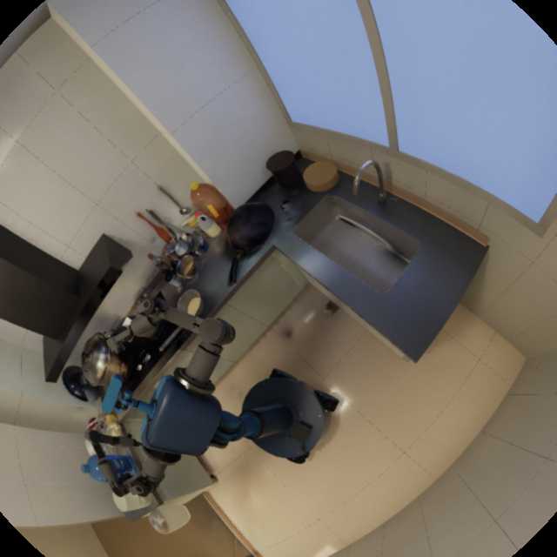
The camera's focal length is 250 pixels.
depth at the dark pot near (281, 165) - 1333 mm
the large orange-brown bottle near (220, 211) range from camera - 1429 mm
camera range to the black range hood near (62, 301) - 939 mm
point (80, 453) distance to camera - 1131 mm
